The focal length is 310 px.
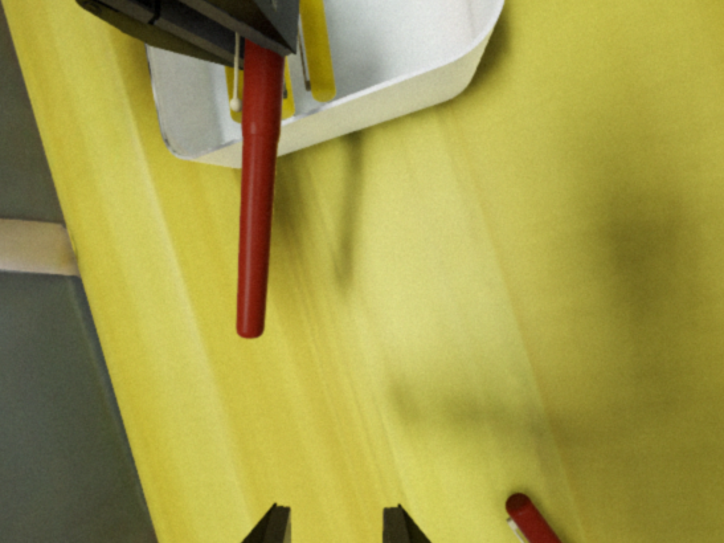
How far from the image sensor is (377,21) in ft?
0.59

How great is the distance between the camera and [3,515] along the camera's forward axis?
0.20 metres

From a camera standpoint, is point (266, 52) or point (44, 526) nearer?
point (266, 52)

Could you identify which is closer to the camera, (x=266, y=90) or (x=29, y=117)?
(x=266, y=90)

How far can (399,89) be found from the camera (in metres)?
0.14

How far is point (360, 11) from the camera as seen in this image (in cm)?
18.2

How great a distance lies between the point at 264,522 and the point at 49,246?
33.3cm

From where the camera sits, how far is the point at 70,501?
23.9cm

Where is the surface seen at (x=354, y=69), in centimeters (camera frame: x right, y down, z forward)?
(-0.7, -11.8, 18.5)

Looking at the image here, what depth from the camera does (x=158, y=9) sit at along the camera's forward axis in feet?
0.31

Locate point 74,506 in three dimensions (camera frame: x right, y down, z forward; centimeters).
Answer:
(-25.4, 20.6, 24.0)

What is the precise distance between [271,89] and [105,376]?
0.34 m

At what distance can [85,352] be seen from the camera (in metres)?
0.28

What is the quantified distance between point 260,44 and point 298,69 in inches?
4.08

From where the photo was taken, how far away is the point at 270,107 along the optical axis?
0.11m

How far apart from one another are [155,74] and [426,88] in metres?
0.16

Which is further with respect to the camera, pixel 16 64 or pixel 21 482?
pixel 16 64
